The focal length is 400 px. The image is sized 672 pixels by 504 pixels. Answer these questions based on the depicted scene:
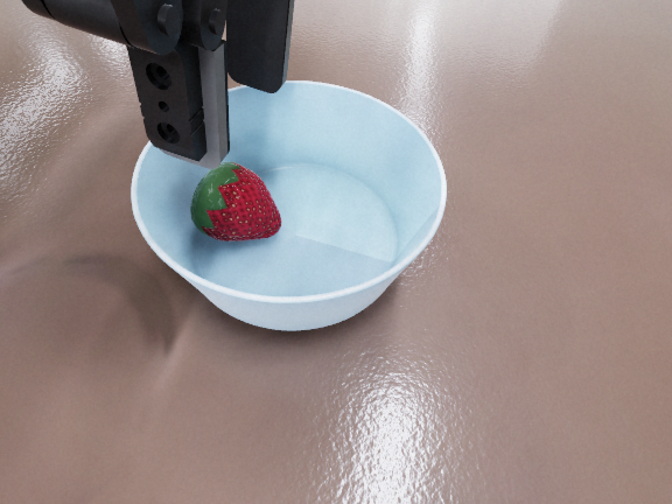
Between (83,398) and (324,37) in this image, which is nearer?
(83,398)

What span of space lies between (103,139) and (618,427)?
11.06 inches

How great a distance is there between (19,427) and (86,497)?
3.6 centimetres

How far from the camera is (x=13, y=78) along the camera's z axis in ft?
0.84

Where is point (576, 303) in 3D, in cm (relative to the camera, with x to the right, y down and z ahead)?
(10.8, 2.3, 18.0)

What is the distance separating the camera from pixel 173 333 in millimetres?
160

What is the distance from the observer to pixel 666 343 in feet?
0.56

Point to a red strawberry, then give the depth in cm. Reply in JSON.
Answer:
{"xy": [242, 193], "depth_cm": 16.1}

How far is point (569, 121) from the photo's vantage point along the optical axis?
26.4cm

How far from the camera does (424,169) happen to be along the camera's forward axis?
0.553ft

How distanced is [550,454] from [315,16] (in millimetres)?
340

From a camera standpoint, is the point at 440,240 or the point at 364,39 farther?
the point at 364,39

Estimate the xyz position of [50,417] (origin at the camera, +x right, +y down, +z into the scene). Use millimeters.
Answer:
(-100, 58, 139)

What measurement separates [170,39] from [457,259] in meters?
0.15

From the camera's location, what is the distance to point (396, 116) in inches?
7.03

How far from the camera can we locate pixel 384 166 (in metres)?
0.19

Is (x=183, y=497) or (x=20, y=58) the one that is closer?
(x=183, y=497)

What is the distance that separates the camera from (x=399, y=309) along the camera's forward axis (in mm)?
173
